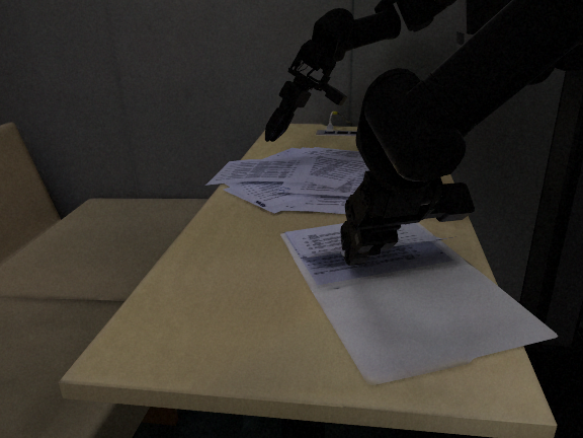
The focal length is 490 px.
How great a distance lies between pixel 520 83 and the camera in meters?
0.480

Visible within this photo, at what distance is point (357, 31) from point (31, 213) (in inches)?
58.87

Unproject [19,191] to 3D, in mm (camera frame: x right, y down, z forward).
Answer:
(-1088, -112, 1963)

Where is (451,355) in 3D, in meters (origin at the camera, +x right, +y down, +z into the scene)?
(0.215, 0.182, 0.652)

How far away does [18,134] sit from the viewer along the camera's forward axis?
201.1 centimetres

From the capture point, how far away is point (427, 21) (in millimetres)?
1362

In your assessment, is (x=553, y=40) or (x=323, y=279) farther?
(x=323, y=279)

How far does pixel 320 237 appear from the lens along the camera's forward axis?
97.2cm

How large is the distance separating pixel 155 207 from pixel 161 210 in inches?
1.91

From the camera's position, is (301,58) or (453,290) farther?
(301,58)

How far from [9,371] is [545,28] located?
4.068 ft

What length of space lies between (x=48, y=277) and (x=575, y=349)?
4.853 ft

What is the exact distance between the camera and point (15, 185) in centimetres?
194.8

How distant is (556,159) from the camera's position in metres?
1.085

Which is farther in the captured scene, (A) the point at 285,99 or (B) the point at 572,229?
(A) the point at 285,99

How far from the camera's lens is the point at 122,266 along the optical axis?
1.557 meters

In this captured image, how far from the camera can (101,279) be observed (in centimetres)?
148.7

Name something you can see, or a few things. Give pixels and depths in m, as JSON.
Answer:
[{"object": "white folder", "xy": [398, 323], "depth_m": 0.718}, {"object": "printed sheet", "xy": [249, 166], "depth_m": 1.392}]
